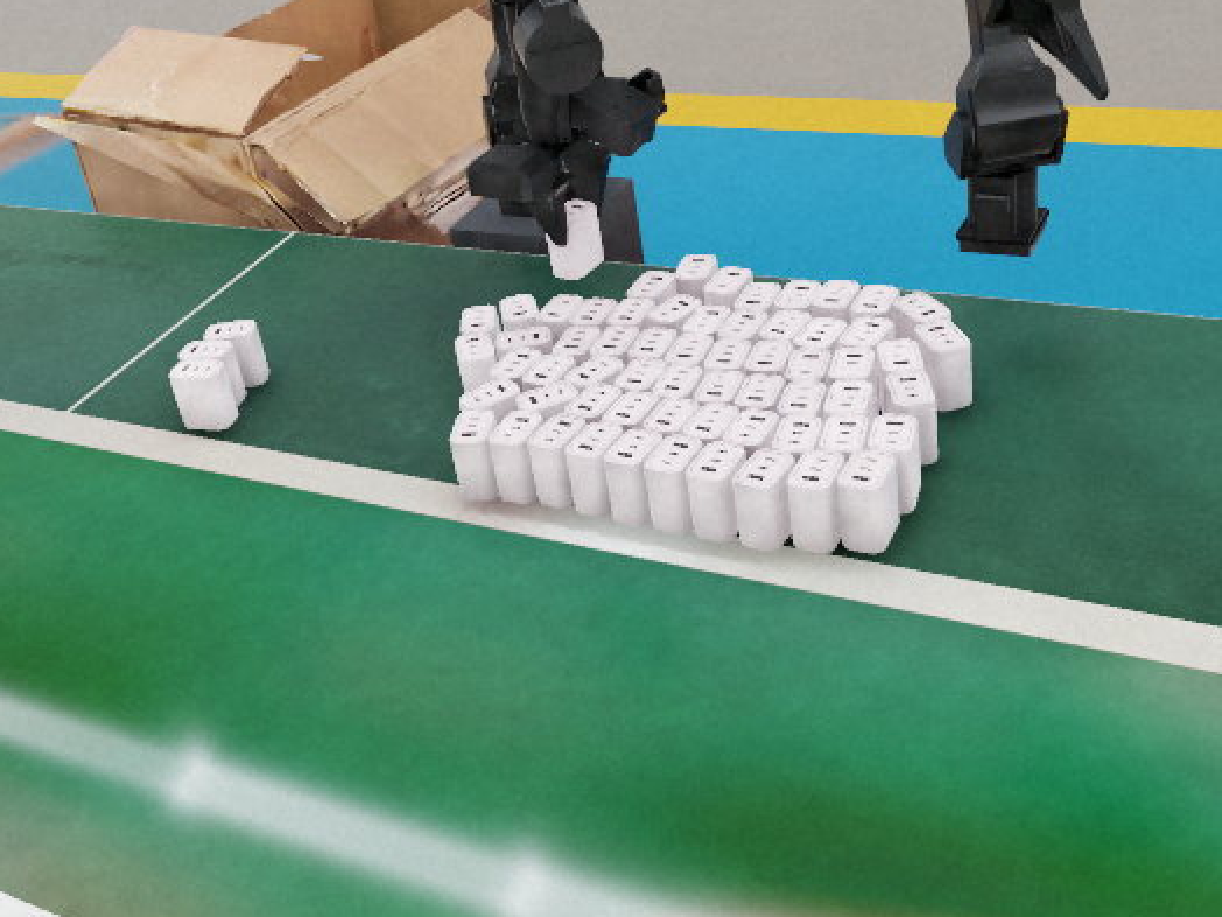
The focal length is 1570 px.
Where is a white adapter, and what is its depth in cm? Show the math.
Location: (703, 486)
Endpoints: (708, 538), (718, 441)
Apparent span = sqrt((718 - 708)^2 + (538 - 441)^2) = 98 px
Physical span: about 6.6 cm
Distance = focal length * physical span / apparent span = 1570 * 6.6 / 98 = 105.7 cm
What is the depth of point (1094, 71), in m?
0.913
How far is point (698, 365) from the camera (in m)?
1.165
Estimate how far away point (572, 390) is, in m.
1.161
